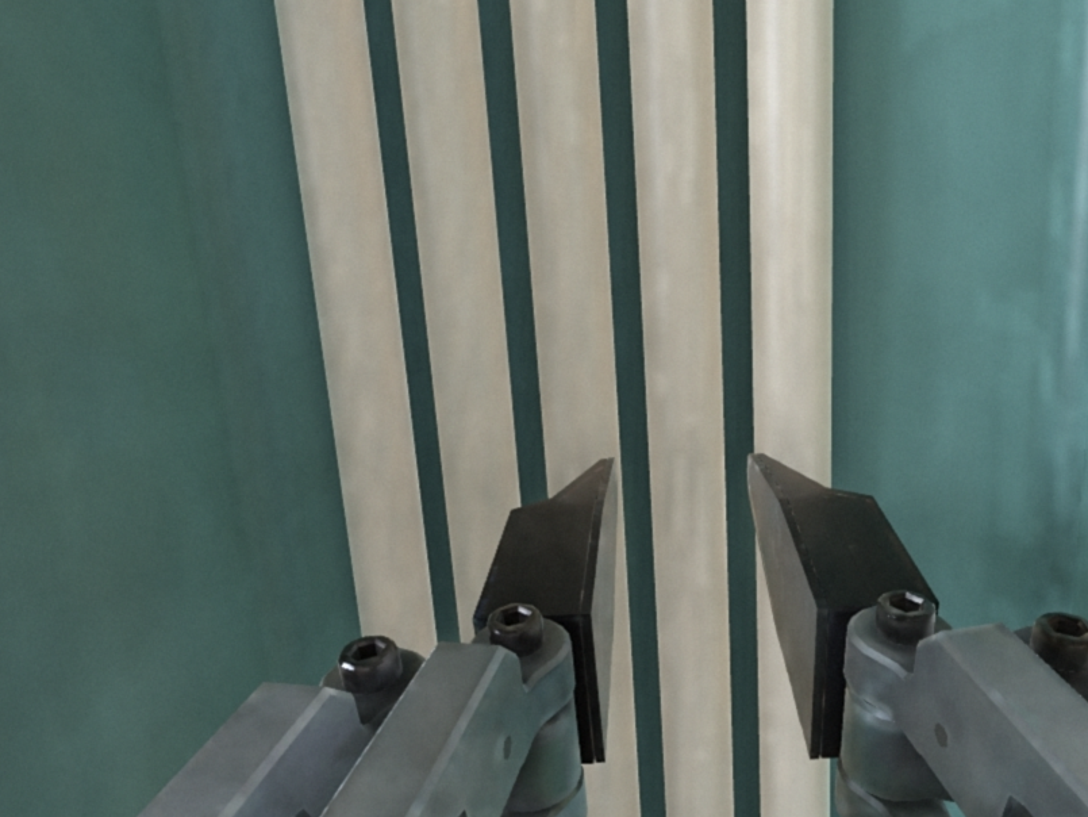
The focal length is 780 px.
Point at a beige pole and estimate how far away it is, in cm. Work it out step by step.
Pixel: (337, 45)
Endpoints: (319, 320), (398, 309)
Span in the image = √((398 − 319)² + (320 − 309)²) = 80 px
True span ≈ 1.5 cm
Distance from the camera = focal length × true span / span in the image = 780 × 1.5 / 80 = 14.6 cm
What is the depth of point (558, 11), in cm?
14.0
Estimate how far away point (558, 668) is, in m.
0.072
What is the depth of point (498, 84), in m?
0.160
